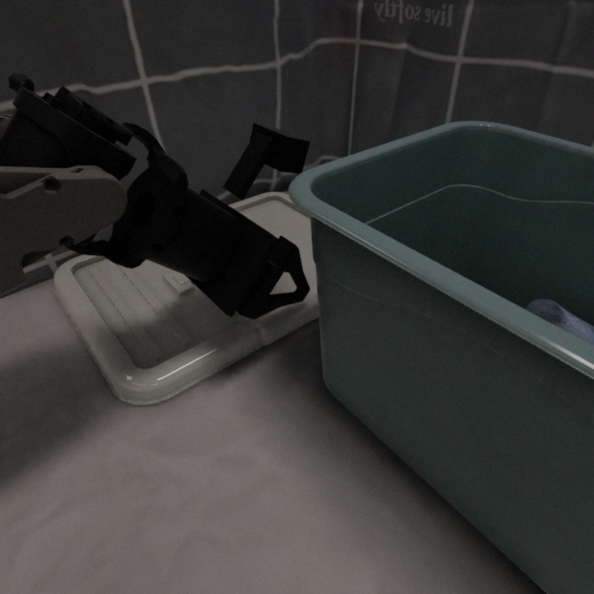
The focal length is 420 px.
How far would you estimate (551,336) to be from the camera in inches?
5.96

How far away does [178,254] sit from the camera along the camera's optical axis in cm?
27.6

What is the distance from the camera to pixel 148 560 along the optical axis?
25.3 centimetres

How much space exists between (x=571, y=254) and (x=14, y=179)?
1.204 ft

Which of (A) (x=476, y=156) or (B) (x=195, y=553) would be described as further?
(A) (x=476, y=156)

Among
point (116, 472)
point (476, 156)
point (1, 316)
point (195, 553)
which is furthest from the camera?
point (1, 316)

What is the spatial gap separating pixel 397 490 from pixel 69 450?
0.239 meters

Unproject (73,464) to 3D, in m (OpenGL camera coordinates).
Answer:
(-0.161, -0.120, -0.301)

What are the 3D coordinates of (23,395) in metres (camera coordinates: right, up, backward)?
(-0.227, -0.082, -0.347)

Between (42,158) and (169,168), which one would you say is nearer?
(42,158)

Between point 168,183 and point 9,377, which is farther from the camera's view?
point 9,377

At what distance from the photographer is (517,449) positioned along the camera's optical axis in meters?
0.202

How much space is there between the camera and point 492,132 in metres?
0.339

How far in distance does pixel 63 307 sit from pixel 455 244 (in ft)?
1.298

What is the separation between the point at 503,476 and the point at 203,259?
22.1 cm

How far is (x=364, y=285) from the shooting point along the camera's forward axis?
0.778ft

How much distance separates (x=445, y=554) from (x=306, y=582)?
3.42 inches

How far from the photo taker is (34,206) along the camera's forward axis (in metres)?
0.185

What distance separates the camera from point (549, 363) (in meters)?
0.165

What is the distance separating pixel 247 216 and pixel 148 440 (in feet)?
1.070

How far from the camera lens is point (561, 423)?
0.572 feet

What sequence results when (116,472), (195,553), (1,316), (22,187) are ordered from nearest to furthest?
(22,187)
(195,553)
(116,472)
(1,316)

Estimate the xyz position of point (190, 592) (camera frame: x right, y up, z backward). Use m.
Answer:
(-0.061, -0.170, -0.241)
